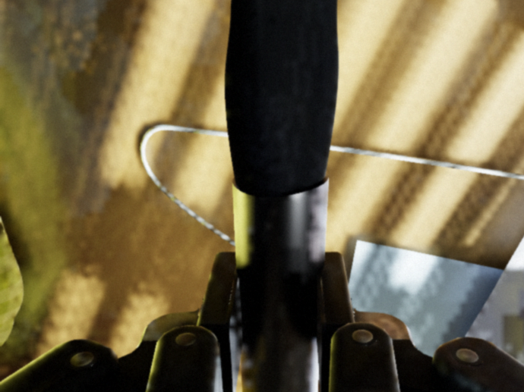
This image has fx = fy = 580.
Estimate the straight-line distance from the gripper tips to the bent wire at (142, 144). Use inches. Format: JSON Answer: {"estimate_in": 4.2}
